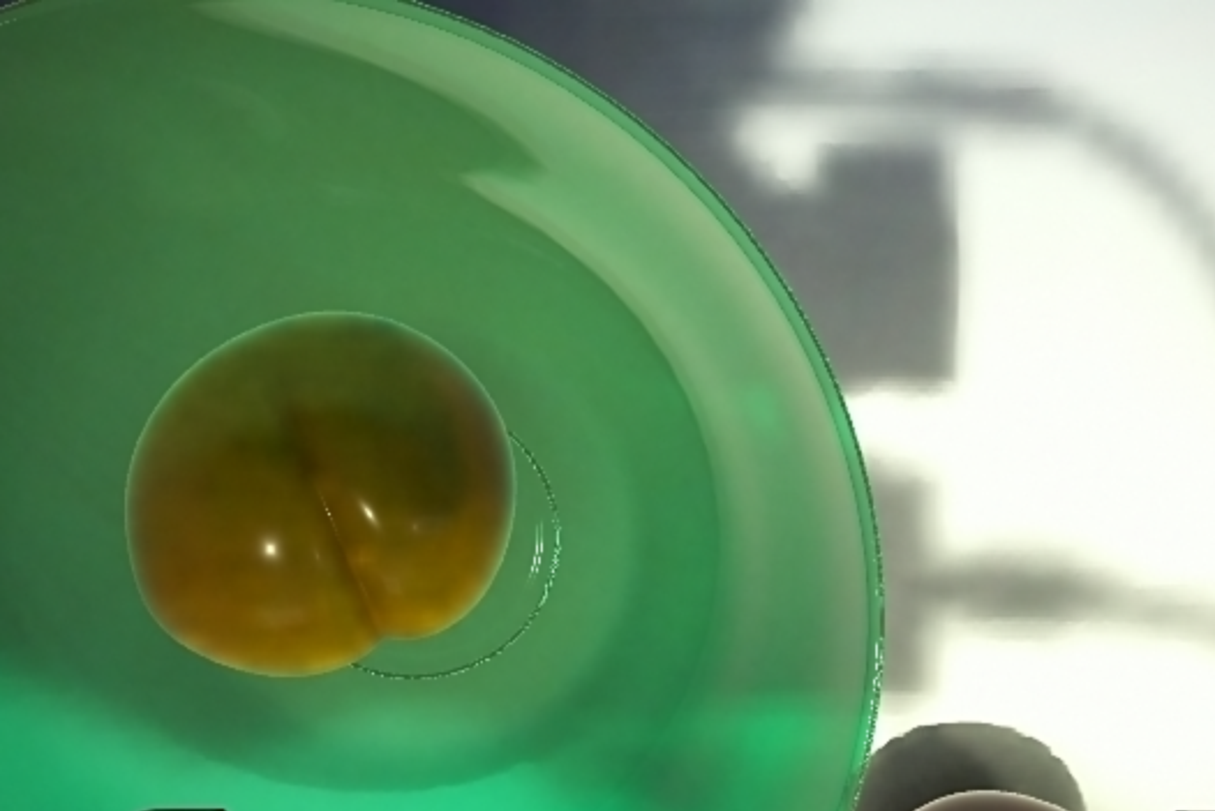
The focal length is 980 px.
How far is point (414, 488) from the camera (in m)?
0.14
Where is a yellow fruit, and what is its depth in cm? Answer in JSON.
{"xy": [352, 518], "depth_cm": 13.8}
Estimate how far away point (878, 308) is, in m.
0.19
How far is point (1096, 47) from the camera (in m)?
0.19
